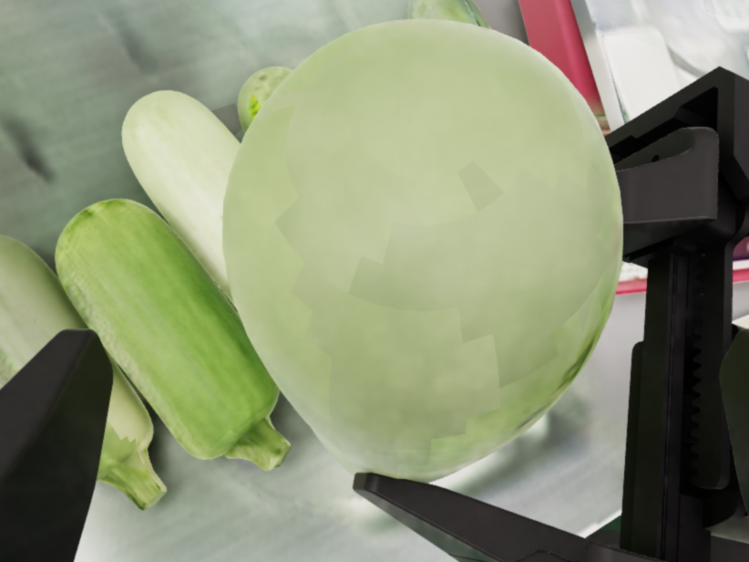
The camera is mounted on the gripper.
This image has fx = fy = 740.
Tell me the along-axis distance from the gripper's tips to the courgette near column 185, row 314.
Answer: Something like 8.5 in.
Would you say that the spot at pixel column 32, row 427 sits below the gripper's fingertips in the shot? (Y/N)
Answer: Y.
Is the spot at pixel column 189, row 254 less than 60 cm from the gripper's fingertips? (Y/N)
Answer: Y
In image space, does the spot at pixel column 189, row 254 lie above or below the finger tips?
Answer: In the photo, the spot at pixel column 189, row 254 is above the finger tips.
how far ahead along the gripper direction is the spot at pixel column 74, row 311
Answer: Something like 8.9 in.
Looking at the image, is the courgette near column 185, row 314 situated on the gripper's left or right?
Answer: The answer is left.
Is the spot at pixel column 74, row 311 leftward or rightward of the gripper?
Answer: The spot at pixel column 74, row 311? left.
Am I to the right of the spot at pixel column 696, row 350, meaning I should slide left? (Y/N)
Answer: N
